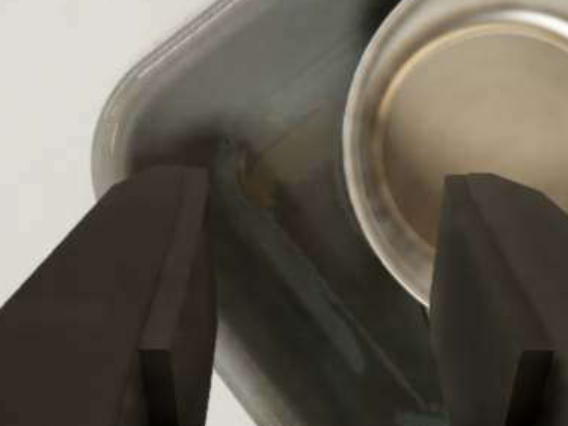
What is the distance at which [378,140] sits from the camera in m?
0.256

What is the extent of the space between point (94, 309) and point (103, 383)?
10 mm

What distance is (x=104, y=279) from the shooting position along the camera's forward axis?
0.215ft

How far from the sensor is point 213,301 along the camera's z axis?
0.289 ft

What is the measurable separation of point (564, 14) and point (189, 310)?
0.742 ft

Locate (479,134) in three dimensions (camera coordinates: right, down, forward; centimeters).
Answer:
(7.3, -2.9, 25.4)

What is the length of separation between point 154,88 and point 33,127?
0.127 feet

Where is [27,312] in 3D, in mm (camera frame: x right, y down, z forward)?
(-23, 9, 61)

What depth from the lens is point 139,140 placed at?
205 millimetres

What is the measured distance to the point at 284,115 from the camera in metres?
0.257

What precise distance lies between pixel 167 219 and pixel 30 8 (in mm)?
153

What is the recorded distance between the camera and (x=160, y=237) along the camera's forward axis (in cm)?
7.2

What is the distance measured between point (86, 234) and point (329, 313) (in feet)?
0.633

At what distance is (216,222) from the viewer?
0.796 ft

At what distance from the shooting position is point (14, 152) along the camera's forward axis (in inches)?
8.00

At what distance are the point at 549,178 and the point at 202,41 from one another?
0.460 ft

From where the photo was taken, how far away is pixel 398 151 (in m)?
0.256

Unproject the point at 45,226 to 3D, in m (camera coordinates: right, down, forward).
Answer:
(-0.071, 0.004, 0.204)
